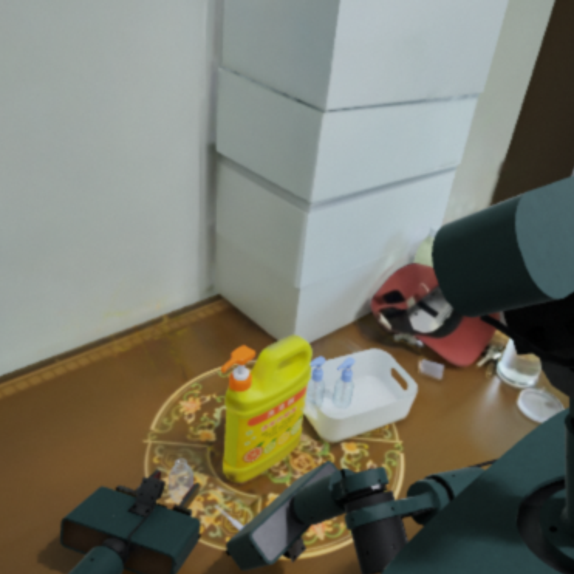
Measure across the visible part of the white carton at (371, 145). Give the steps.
Physical span: about 54.9 cm
Opposite edges: (216, 130), (462, 155)
Apparent span = sqrt((462 - 216)^2 + (155 - 130)^2) = 247 px
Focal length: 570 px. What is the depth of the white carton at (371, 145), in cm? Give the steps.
Distance = focal length * physical span / apparent span = 570 * 54.9 / 247 = 126.7 cm
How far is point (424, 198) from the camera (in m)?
1.292
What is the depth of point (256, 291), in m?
1.225
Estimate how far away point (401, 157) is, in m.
1.146
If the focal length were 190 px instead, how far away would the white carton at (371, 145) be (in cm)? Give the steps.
Distance = focal length * physical span / apparent span = 190 * 54.9 / 247 = 42.2 cm
